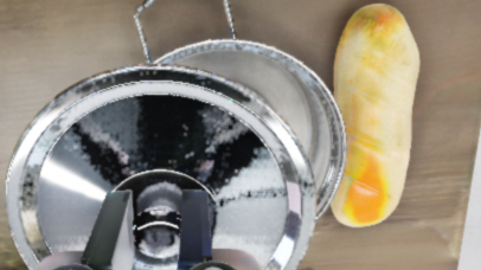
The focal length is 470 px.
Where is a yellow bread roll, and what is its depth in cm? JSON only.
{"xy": [382, 158], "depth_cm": 19.9}
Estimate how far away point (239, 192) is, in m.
0.15
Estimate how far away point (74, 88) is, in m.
0.13
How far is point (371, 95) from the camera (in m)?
0.19
